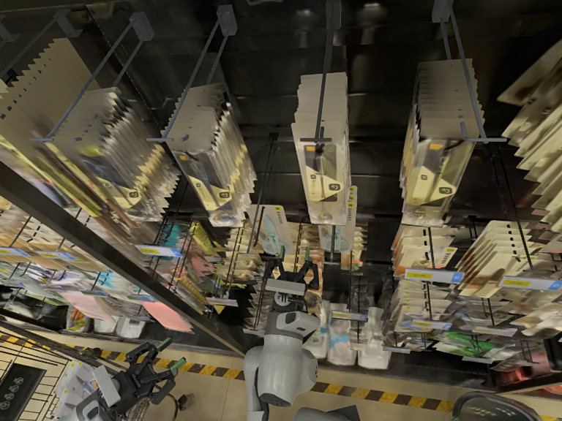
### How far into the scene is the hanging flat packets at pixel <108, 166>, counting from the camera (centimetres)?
Somewhere near 57.4 centimetres.

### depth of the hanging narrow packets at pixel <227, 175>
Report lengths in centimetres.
The hanging narrow packets at pixel <227, 175> sits about 57.9 centimetres away.

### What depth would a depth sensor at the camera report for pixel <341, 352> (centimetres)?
Roughly 175.5 centimetres from the viewpoint.

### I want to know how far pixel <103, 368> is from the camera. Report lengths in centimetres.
It's 70.5 centimetres away.

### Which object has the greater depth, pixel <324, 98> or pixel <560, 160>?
Pixel <560, 160> is more distant.

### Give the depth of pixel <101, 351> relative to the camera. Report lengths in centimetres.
Close to 205.0 centimetres.

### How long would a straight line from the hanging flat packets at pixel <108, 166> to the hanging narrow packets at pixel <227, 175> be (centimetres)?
Roughly 20.1 centimetres in a straight line.

